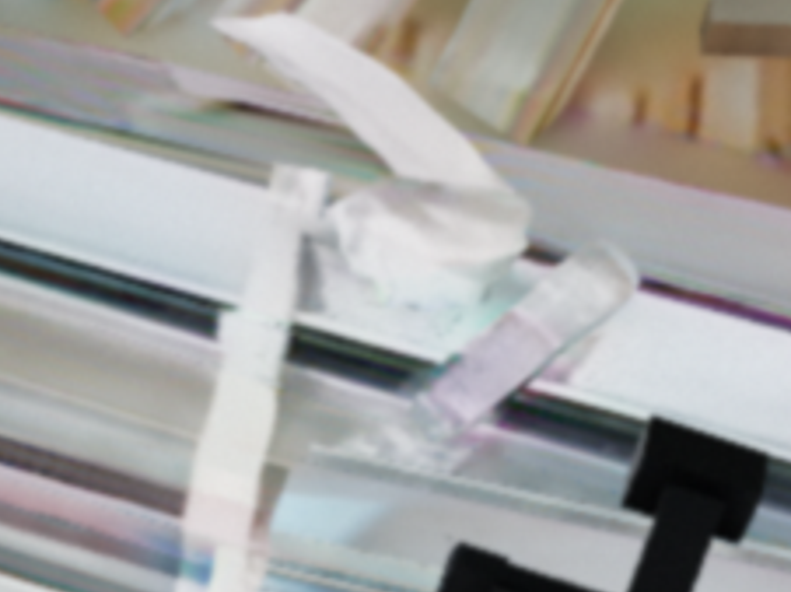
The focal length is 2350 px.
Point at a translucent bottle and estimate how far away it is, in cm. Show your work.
Pixel: (579, 306)
Edge pixels: (430, 418), (626, 257)
Size in the image = sqrt((626 - 430)^2 + (418 - 257)^2) = 254 px
Physical size: about 14.0 cm
Depth = focal length * physical size / size in the image = 2350 * 14.0 / 254 = 129.5 cm
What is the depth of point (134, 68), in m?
1.492
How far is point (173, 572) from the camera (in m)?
1.328
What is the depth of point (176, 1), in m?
1.796
